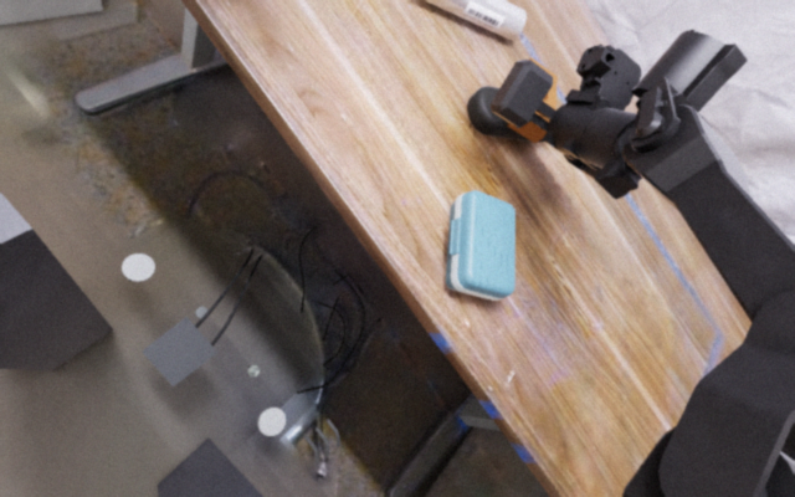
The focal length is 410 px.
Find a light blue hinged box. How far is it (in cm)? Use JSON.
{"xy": [485, 236], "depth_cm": 46.5}
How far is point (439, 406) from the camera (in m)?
1.43
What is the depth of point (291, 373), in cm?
121.0
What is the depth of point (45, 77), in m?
1.09
